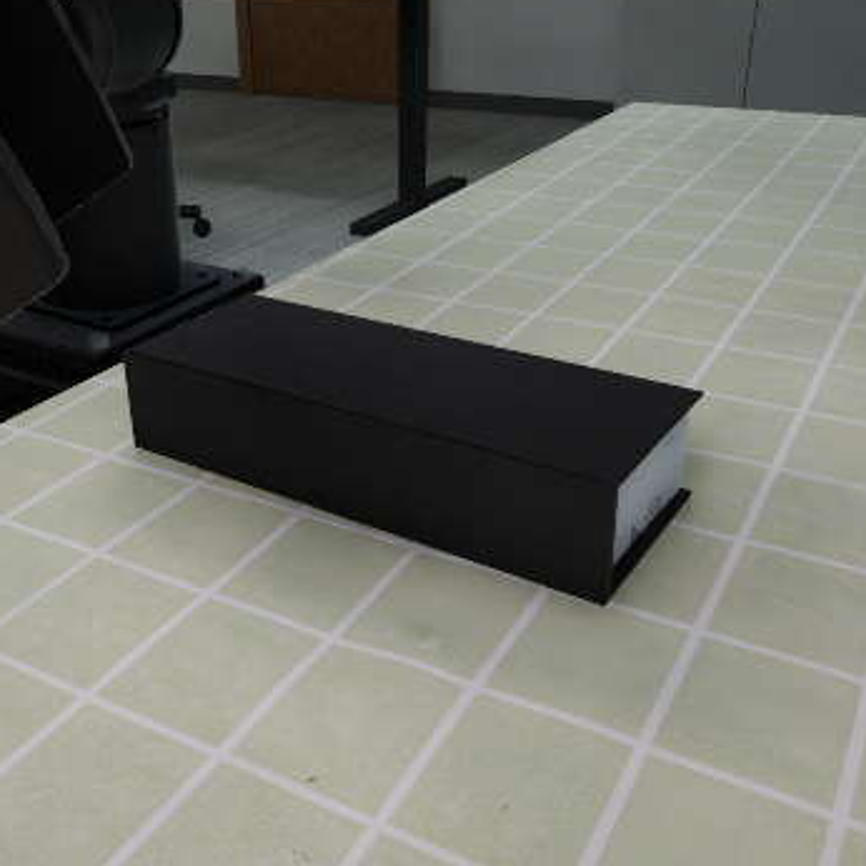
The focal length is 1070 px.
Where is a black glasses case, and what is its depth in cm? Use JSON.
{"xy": [584, 511], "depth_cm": 26.8}
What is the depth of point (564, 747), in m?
0.232
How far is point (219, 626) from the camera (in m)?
0.275
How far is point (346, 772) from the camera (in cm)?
22.8
